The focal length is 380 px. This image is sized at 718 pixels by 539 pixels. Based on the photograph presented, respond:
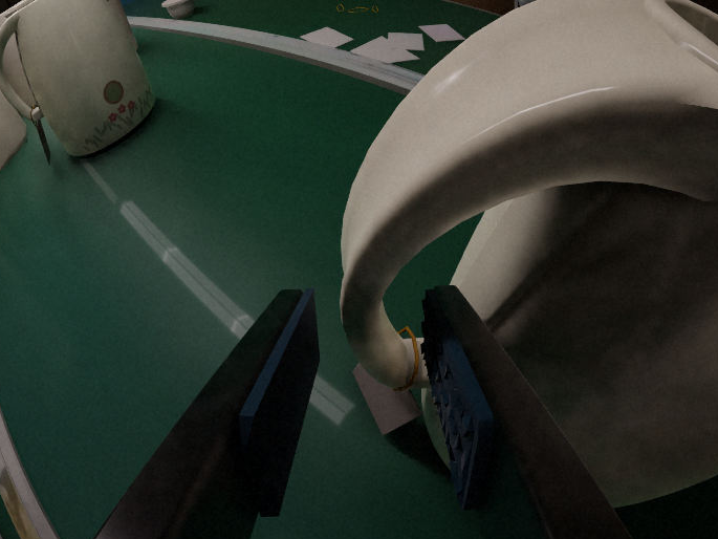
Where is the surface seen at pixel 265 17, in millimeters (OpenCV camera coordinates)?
(-173, -466, 577)

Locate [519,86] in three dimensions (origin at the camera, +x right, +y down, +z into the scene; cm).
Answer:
(2.1, -2.4, 4.2)

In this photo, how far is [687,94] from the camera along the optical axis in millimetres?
27

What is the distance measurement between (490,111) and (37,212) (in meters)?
0.49

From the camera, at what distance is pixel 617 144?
0.04 meters

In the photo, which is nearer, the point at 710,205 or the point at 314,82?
the point at 710,205

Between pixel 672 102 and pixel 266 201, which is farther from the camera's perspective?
pixel 266 201

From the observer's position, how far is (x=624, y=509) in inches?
6.16

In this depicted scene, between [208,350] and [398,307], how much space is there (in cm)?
12.9

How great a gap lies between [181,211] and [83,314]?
4.88 inches

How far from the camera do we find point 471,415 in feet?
0.15

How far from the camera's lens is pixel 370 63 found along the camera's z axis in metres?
0.42

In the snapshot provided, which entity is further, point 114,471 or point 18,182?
point 18,182

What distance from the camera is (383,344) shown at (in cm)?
10.7

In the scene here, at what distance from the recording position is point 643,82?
3.0cm

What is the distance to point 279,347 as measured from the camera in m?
0.06

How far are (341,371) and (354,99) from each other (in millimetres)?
295
